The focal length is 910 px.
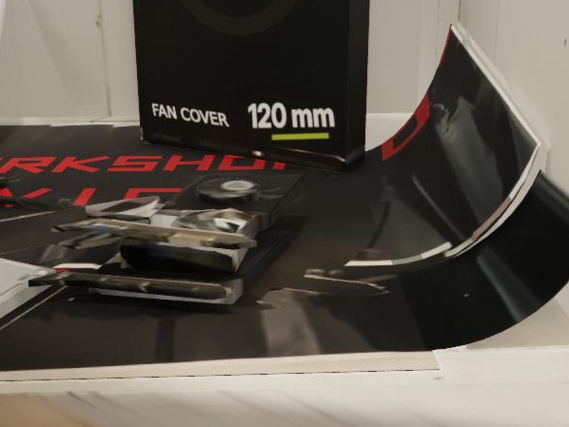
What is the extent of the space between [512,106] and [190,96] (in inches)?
13.98

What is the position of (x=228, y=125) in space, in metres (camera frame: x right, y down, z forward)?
(-0.056, -0.088, 0.908)

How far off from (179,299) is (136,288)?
3.1 cm

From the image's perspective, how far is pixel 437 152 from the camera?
80.3cm

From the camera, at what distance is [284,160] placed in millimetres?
891

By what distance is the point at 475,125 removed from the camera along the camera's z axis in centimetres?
75.3

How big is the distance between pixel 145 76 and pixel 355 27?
235 mm

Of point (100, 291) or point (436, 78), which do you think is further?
point (436, 78)

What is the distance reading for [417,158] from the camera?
83.2 cm

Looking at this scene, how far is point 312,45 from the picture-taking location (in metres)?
0.838

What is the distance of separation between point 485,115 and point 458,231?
0.385ft

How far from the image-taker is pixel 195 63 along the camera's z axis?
0.903 m

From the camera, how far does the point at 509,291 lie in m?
0.575

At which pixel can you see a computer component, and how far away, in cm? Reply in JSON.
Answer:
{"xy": [245, 197], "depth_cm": 66.9}

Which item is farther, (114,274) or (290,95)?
(290,95)

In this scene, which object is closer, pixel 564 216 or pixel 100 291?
pixel 564 216

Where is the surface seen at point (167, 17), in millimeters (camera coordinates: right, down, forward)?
(-115, -194, 901)

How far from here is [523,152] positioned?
25.49 inches
